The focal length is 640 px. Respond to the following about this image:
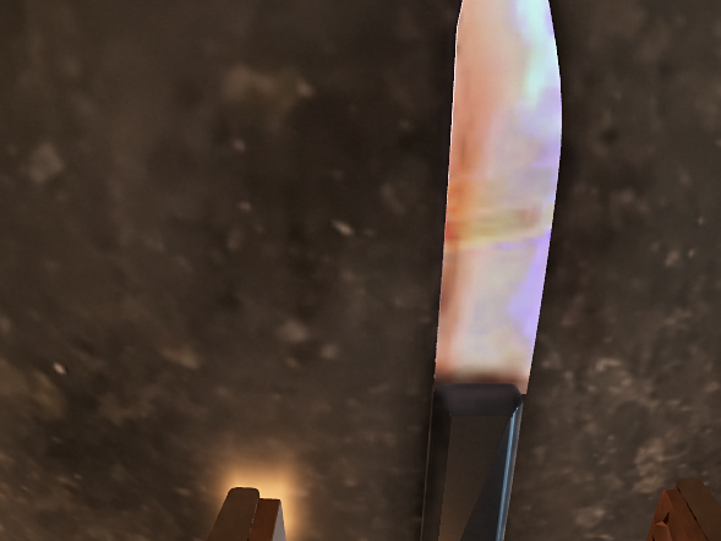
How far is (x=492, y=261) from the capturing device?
8.8 cm

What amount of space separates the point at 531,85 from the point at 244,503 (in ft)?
0.22

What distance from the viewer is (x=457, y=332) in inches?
3.66

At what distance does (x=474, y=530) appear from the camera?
0.10 meters

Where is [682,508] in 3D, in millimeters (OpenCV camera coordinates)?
(44, 32, 76)

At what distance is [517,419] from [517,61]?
5.3cm

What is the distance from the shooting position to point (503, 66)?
7.6 centimetres

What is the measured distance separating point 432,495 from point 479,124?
61 millimetres

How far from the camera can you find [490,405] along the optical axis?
0.09 metres

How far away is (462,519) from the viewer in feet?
0.34

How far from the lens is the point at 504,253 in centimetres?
8.7

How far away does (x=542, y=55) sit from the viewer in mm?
76

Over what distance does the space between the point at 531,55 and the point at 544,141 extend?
1.1cm

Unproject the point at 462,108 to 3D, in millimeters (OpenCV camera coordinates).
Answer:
(13, -21, 79)
